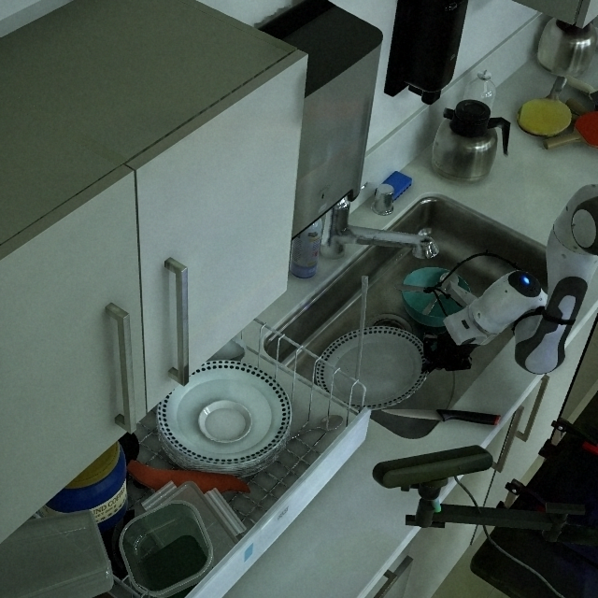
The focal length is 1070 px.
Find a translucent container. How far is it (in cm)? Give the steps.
Pixel: (172, 551)
Opposite edges: (126, 567), (207, 532)
Size in the image = √((207 - 126)² + (567 - 532)²) = 88 px
Actual size ≈ 15.1 cm
Depth = focal length × actual size / size in the image = 1070 × 15.1 / 88 = 183.6 cm
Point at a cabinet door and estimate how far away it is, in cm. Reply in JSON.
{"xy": [190, 219], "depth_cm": 141.2}
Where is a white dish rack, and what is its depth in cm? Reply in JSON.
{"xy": [227, 575], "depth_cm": 182.4}
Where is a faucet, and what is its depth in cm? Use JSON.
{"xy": [334, 241], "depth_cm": 250.1}
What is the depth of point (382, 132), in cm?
262.1
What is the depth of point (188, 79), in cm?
139.3
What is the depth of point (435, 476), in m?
1.47
